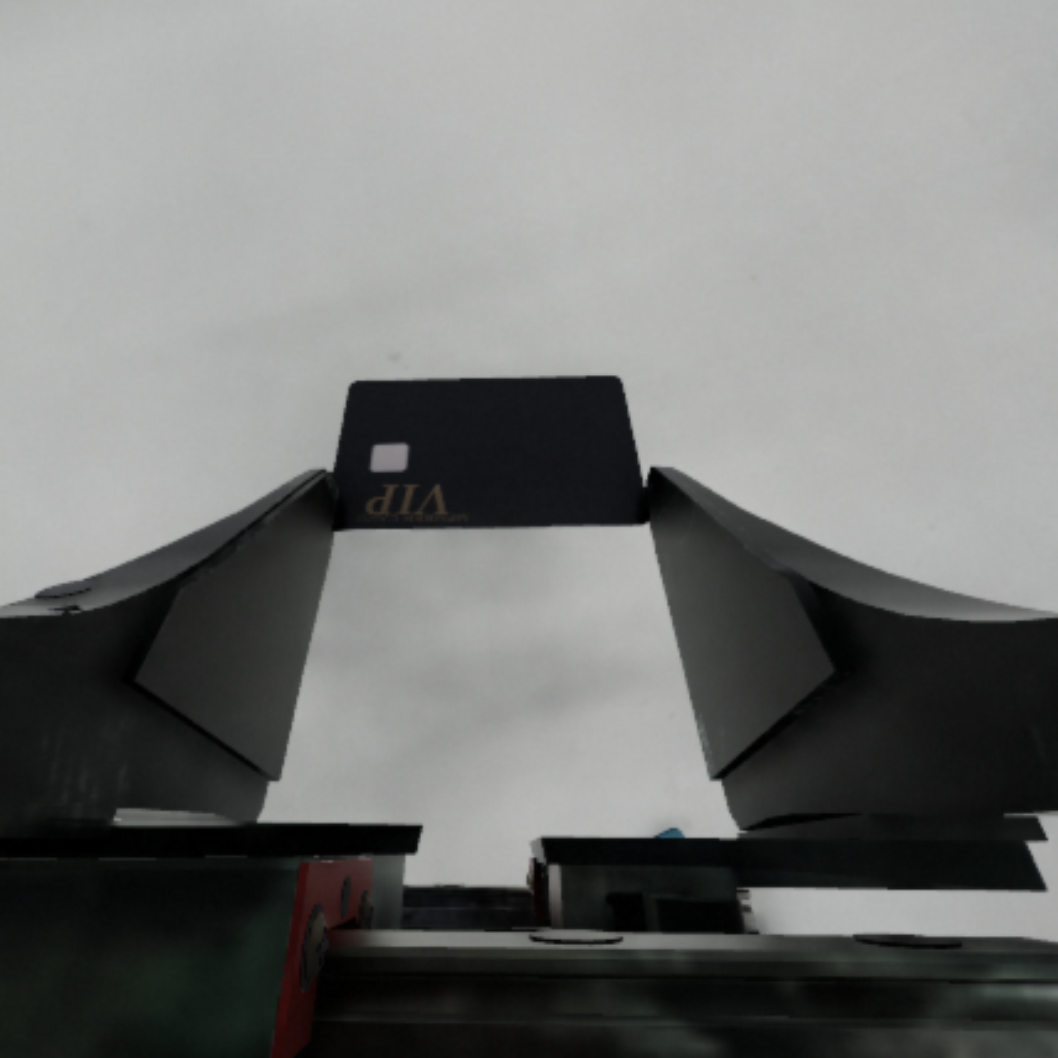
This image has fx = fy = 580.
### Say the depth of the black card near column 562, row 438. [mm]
Its depth is about 168 mm.

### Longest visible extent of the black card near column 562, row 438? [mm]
It's 86 mm long.

